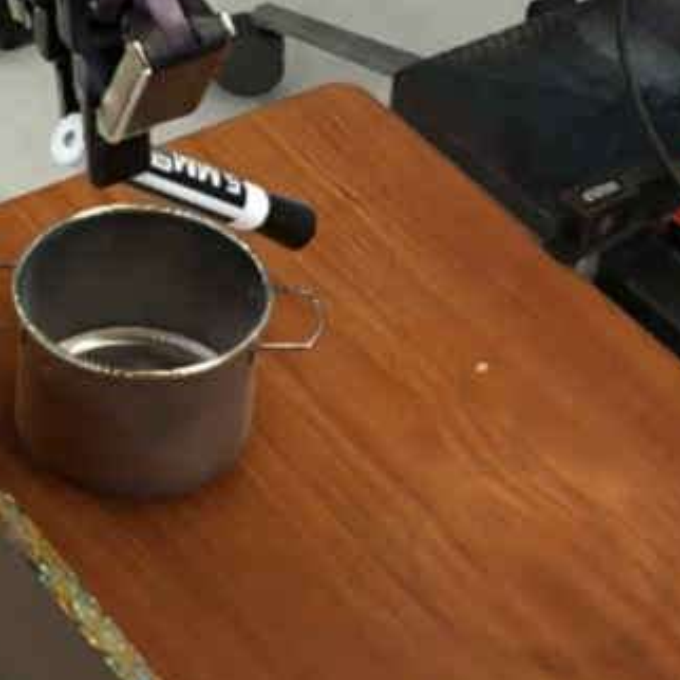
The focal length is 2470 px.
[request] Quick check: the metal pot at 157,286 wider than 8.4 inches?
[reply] no
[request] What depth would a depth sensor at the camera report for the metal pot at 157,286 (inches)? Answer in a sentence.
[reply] It's roughly 38.3 inches from the lens.
